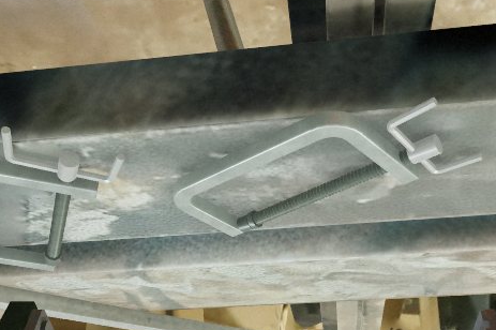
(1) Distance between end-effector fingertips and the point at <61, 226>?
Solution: 21.5 centimeters.
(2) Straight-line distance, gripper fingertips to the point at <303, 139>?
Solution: 12.3 centimeters.
